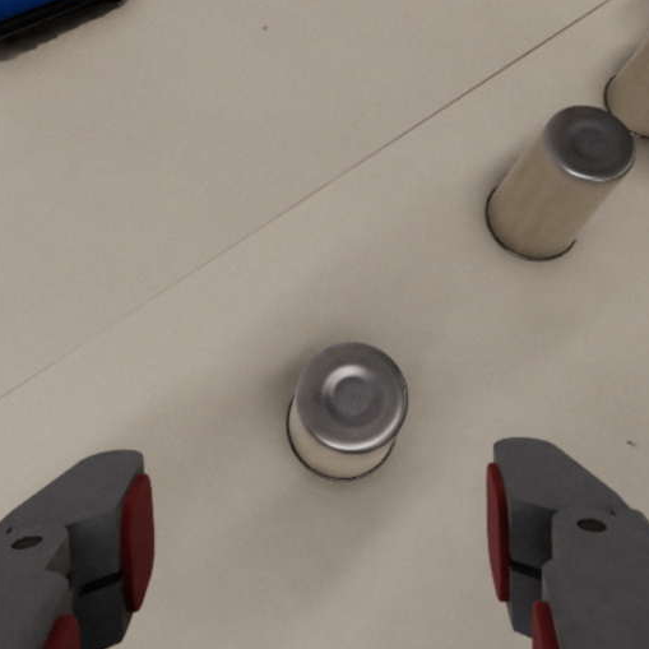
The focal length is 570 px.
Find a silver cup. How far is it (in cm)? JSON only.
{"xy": [337, 429], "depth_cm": 22.8}
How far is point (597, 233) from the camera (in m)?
0.361
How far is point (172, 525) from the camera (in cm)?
28.8
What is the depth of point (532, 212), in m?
0.315
